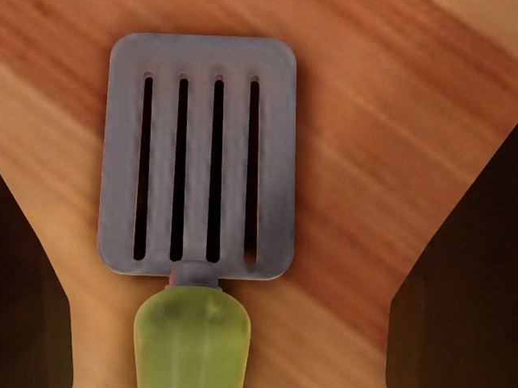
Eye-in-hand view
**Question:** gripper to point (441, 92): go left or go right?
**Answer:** right

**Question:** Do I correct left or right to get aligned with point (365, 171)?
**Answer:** right

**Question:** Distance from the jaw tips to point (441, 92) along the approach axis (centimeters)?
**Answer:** approximately 5.1 centimeters

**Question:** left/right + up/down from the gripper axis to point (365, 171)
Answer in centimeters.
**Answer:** right: 2.5 centimeters, then up: 1.2 centimeters

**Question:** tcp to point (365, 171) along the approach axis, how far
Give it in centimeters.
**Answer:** approximately 4.3 centimeters

